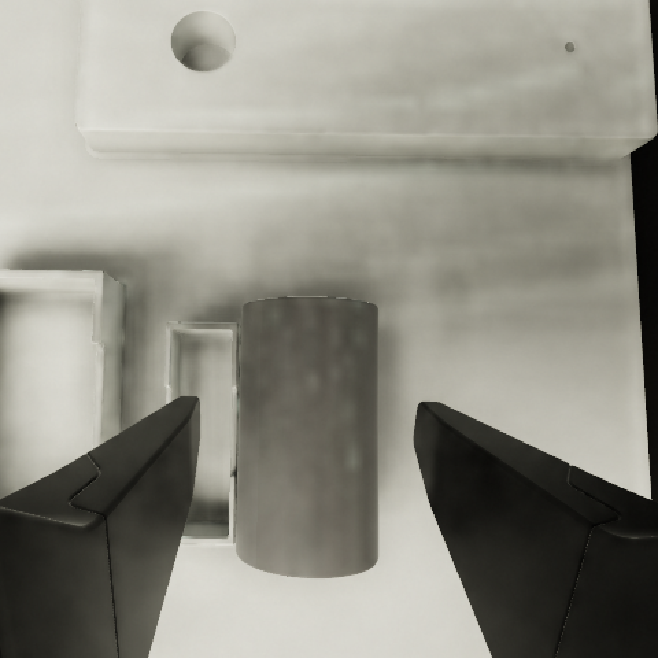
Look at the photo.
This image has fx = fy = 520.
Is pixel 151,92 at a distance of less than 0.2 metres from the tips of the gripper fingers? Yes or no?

Yes

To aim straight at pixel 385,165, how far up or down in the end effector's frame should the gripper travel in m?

Up by 0.052 metres

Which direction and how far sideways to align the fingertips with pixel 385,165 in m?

Right by 0.025 metres

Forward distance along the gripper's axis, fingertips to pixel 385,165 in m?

0.055 metres

